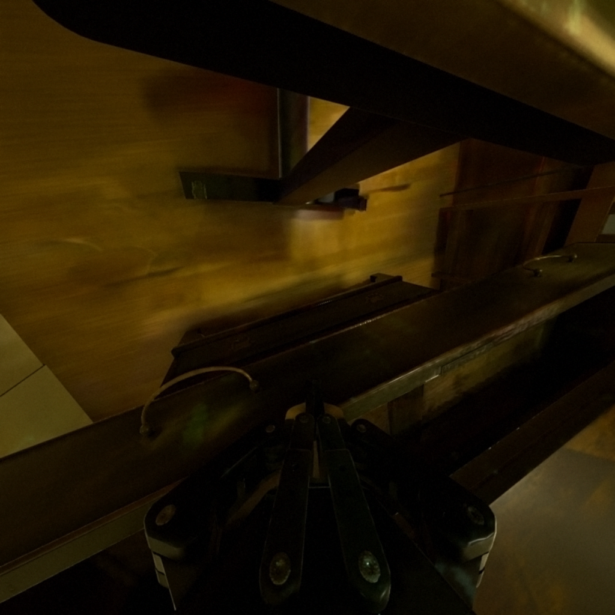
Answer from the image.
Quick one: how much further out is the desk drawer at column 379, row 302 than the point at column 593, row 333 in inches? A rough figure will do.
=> 14 inches
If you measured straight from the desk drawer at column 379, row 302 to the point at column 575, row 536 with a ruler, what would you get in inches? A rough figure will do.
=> 24 inches
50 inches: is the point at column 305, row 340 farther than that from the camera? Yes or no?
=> No
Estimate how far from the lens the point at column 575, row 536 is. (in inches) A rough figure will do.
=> 8 inches
